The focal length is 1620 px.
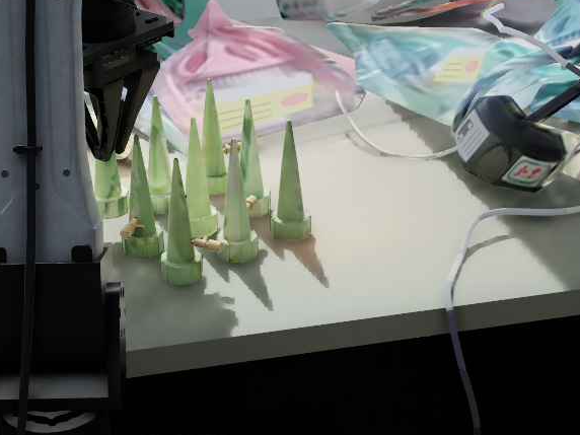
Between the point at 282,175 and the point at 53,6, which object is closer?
the point at 53,6

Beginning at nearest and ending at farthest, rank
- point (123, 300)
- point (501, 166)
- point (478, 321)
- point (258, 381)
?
point (123, 300), point (478, 321), point (501, 166), point (258, 381)

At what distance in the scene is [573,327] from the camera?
1.977 meters

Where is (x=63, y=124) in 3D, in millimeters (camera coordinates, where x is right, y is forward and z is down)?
(-123, 880, -51)

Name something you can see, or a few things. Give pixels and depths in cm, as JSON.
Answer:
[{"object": "green spike", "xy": [178, 254], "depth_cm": 119.6}, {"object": "white cable", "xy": [481, 216], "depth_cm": 125.6}]

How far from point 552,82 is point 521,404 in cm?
65.9

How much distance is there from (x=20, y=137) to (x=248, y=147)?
1.355 ft

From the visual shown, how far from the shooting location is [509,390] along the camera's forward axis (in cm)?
199.7

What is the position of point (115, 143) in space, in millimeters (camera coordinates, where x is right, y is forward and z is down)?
(-132, 1219, -56)

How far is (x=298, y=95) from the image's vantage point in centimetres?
145.3

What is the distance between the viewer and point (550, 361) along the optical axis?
78.44 inches

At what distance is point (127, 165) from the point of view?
1.384m

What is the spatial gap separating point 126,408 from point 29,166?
3.360 feet

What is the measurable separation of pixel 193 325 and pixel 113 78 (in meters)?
0.188

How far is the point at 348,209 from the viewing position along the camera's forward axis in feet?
4.287

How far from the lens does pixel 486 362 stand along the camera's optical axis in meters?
1.968

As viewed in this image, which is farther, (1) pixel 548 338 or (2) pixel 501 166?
(1) pixel 548 338

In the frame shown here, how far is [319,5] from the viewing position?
157.1cm
